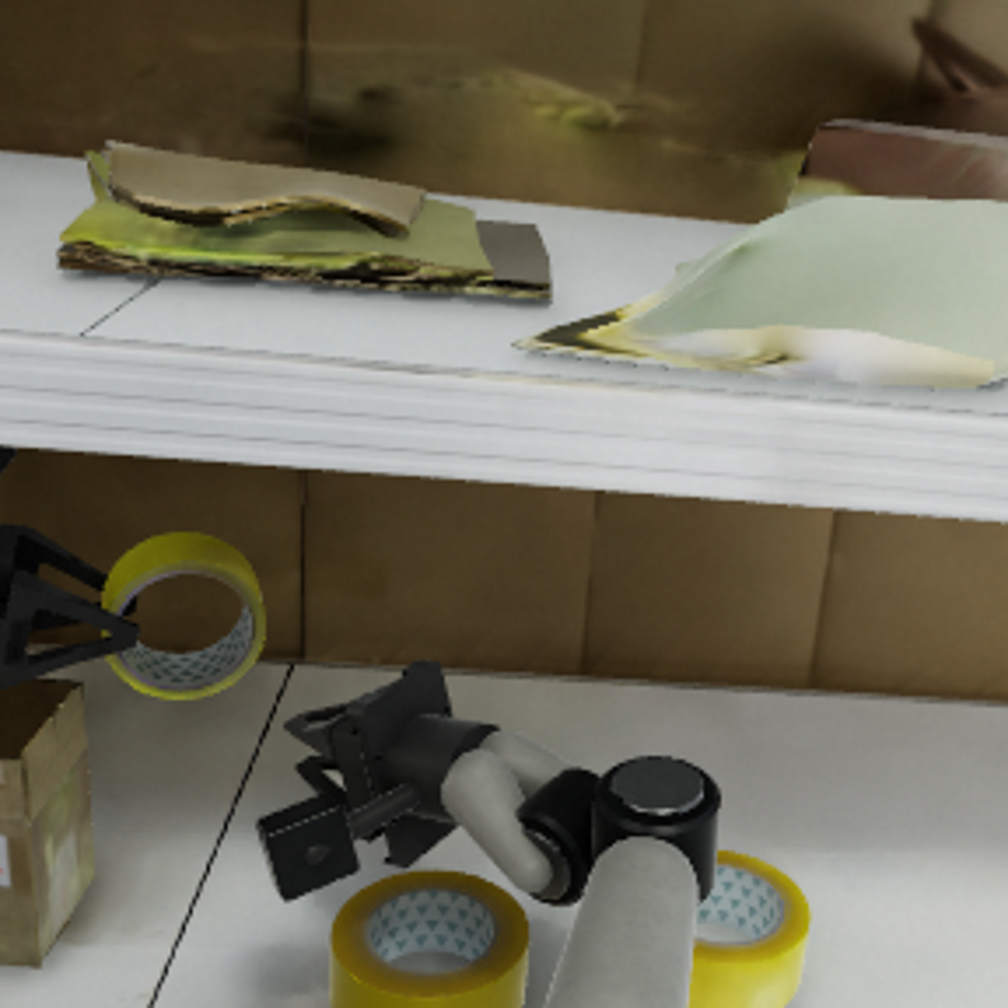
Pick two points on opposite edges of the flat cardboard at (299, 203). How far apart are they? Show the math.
Actual span ≈ 16.5 cm
Edge pixels: (108, 177), (415, 220)
Span in the image = √((415 - 108)² + (220 - 177)²) = 310 px
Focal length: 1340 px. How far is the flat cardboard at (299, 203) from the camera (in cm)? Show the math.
Depth = focal length · actual span / span in the image = 1340 · 16.5 / 310 = 71.3 cm
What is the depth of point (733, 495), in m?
0.629
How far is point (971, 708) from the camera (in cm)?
125.4
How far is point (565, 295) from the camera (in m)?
0.770
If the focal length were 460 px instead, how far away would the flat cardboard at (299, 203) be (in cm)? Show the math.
Depth = focal length · actual span / span in the image = 460 · 16.5 / 310 = 24.5 cm
